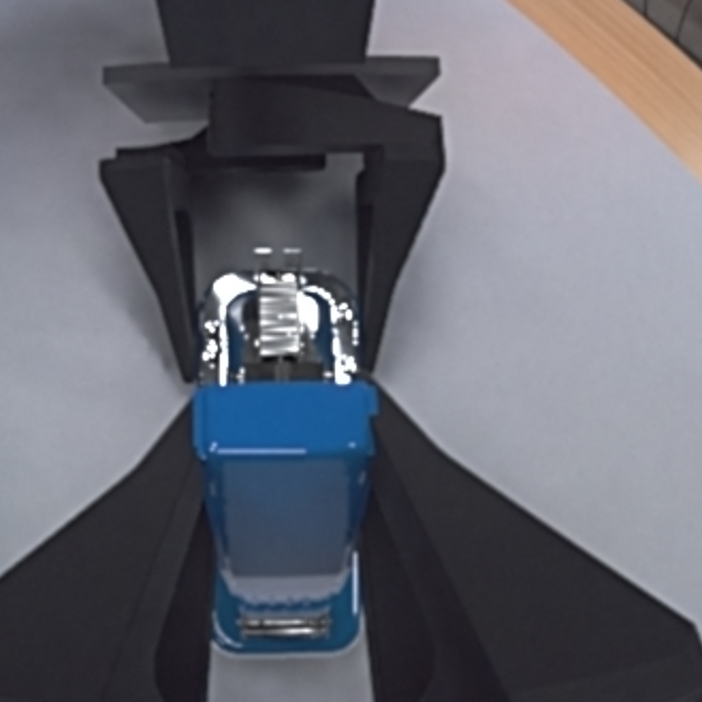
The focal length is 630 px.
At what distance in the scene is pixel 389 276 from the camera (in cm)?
19.7

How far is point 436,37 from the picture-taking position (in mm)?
282

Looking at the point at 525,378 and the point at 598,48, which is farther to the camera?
the point at 598,48

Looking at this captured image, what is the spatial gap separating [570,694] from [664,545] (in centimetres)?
21.4

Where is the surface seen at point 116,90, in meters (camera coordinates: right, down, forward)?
(-0.072, -0.079, 0.173)

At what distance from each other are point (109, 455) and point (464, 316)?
140mm

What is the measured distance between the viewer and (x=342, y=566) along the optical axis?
11.0 cm

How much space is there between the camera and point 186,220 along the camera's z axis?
22.1 centimetres

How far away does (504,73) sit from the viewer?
0.28m

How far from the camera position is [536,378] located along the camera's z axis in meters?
0.23

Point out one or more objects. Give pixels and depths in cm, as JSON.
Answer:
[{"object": "blue stapler", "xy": [278, 585], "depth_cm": 11.8}]

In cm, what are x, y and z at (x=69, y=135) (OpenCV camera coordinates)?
(-12.4, -9.3, 24.6)

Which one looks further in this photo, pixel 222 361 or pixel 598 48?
pixel 598 48

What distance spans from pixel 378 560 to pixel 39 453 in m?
0.16

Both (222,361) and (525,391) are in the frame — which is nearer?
(222,361)

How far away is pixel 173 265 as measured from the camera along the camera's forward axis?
183 millimetres

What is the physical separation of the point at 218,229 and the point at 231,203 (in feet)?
0.04

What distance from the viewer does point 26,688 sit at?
40 mm
